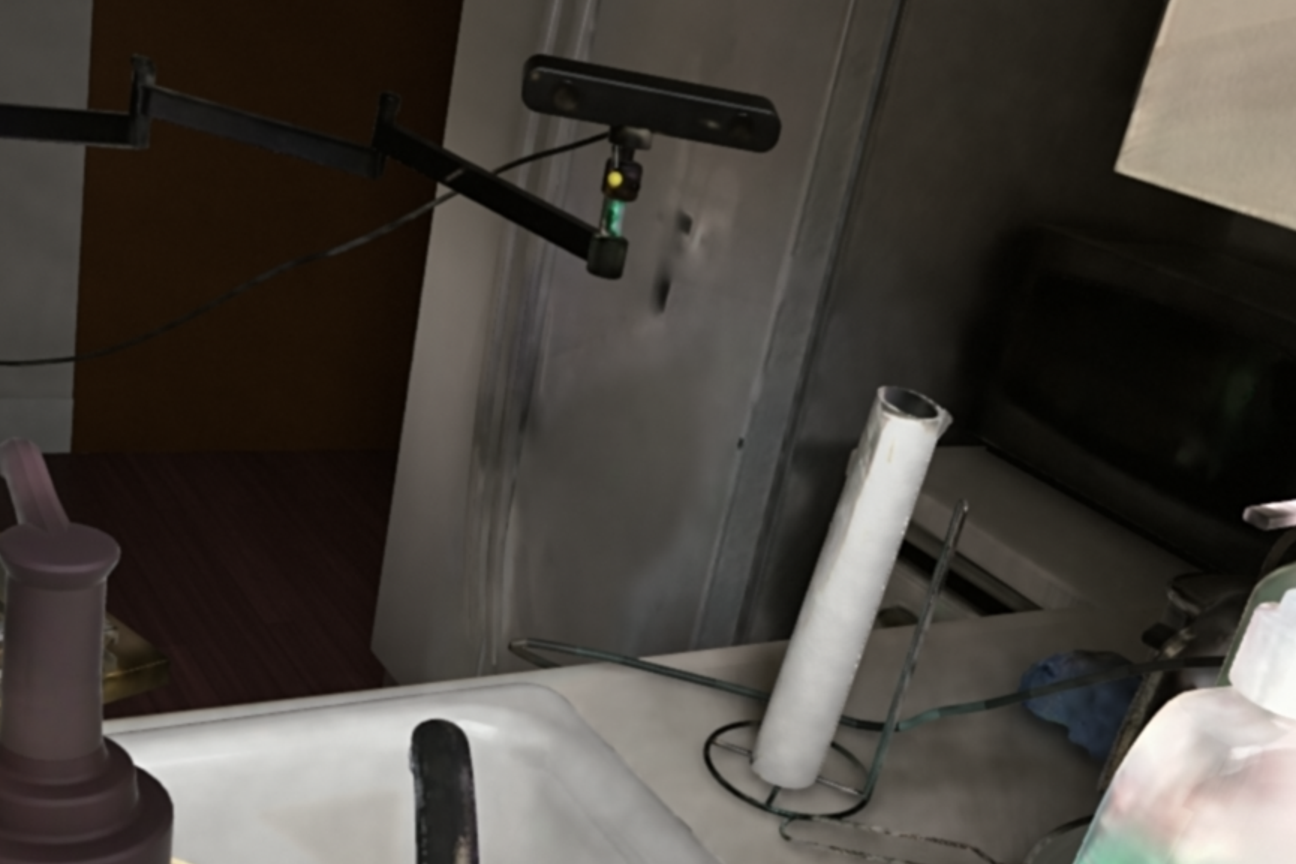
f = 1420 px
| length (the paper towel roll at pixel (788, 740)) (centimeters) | 28.7 |
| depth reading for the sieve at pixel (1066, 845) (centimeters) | 94.1 |
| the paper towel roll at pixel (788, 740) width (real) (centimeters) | 4.8 |
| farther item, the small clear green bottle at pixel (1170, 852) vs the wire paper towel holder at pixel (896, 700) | wire paper towel holder |
